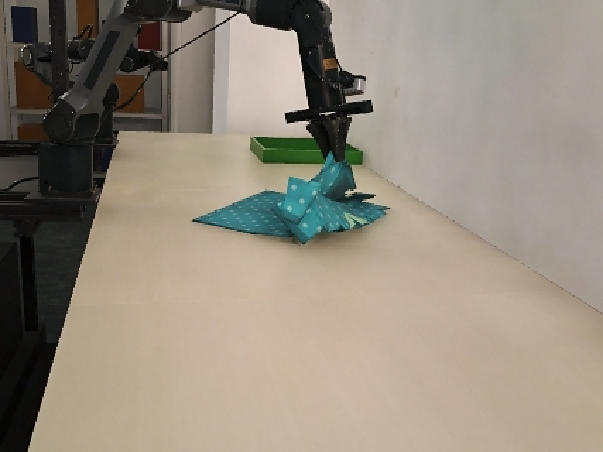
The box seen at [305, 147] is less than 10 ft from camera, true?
yes
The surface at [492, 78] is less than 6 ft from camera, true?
yes
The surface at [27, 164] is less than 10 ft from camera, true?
yes
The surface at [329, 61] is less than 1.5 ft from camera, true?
no
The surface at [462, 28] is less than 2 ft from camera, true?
no
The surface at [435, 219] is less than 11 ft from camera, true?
yes
